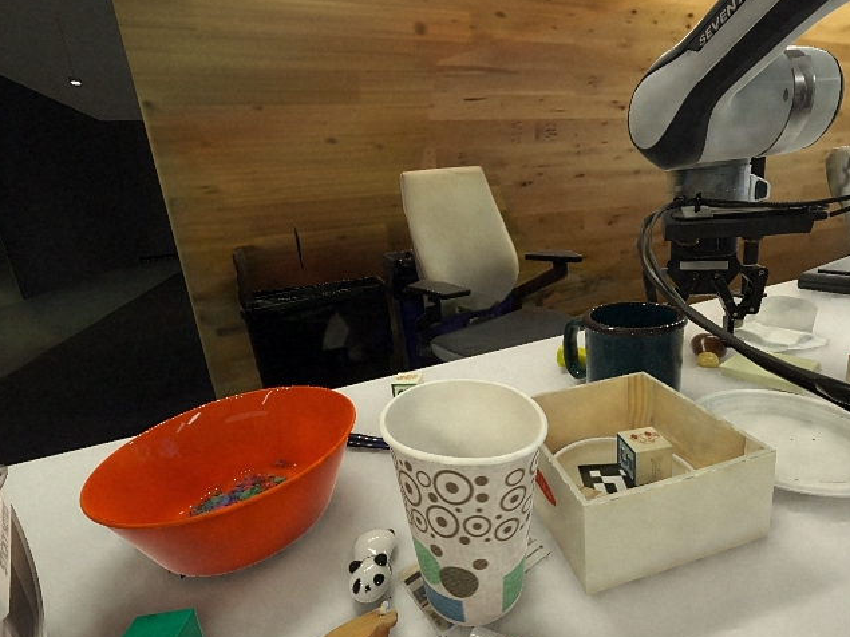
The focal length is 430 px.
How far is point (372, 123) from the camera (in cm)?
186.3
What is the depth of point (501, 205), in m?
2.176
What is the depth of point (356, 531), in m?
0.309
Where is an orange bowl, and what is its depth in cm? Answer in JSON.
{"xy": [273, 457], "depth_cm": 39.4}
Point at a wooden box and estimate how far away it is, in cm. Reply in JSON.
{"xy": [609, 538], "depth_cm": 23.9}
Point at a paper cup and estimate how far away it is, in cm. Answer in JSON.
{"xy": [486, 454], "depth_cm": 27.3}
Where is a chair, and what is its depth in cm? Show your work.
Position in the image: (475, 250)
Edges: (416, 267), (582, 256)
Size in pixels = sqrt((582 - 416)**2 + (267 - 256)**2) = 166 px
Real size ~ 57.3 cm
Distance = focal length * real size / size in pixels = 430 * 57.3 / 166 = 148.4 cm
